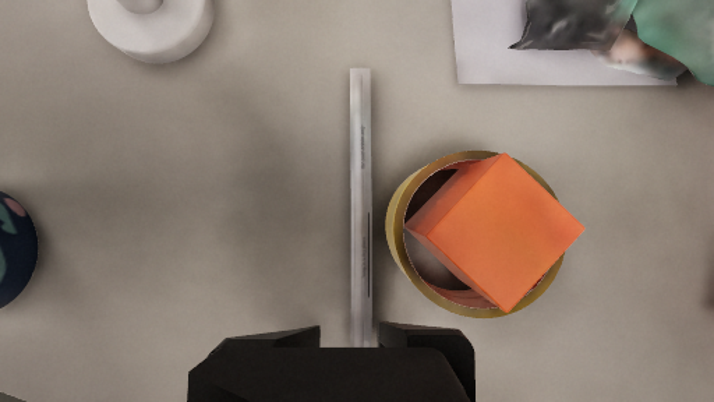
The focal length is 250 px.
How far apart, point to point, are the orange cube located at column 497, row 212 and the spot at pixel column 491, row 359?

Looks like 106 mm.

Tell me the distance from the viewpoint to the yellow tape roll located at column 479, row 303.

The depth is 132 mm.

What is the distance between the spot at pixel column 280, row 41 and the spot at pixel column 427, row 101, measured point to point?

I'd say 102 mm.

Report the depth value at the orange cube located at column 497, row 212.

The orange cube located at column 497, row 212 sits about 107 mm away.

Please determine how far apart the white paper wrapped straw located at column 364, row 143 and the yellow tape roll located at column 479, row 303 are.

Looks like 109 mm.

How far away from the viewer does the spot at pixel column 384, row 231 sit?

Roughly 157 mm.

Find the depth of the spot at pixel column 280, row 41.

161 mm or so.

